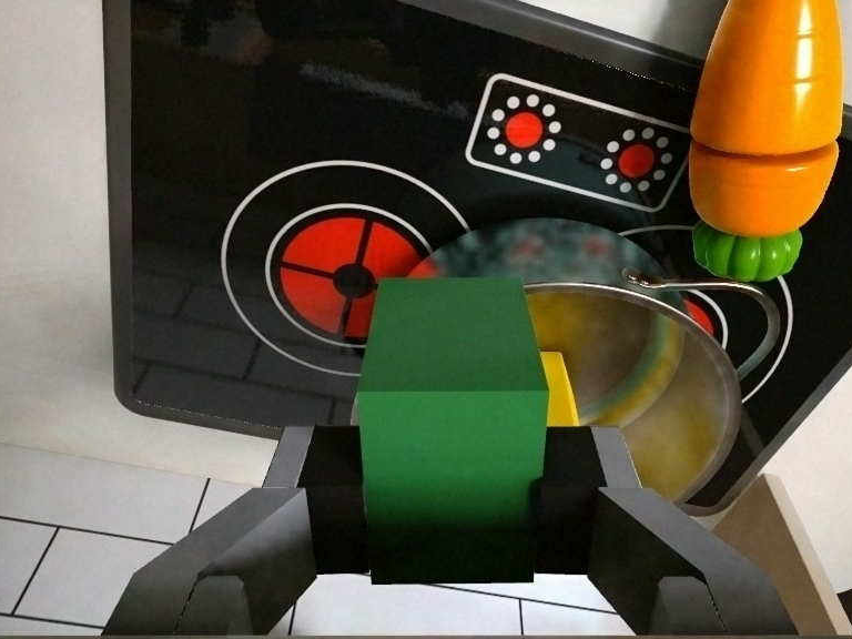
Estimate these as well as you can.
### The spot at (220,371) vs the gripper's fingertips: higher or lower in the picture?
higher

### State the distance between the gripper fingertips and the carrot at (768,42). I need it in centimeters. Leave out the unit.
12.4

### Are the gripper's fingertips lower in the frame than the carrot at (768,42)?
yes

